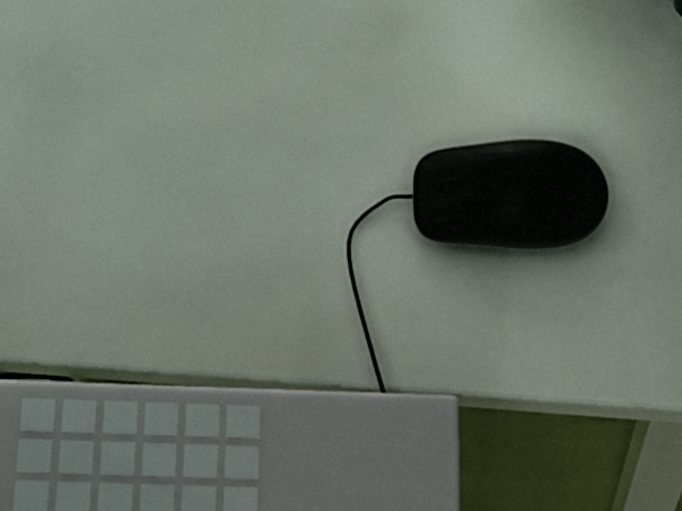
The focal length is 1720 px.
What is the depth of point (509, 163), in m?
0.971
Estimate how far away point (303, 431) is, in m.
0.780
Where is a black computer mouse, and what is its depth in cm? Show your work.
Position in the image: (490, 185)
Edges: (413, 194), (608, 194)
Apparent size = 608 - 413 = 195 px
Physical size ~ 11.1 cm
Depth = focal length * physical size / apparent size = 1720 * 11.1 / 195 = 97.9 cm
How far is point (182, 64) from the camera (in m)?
1.046
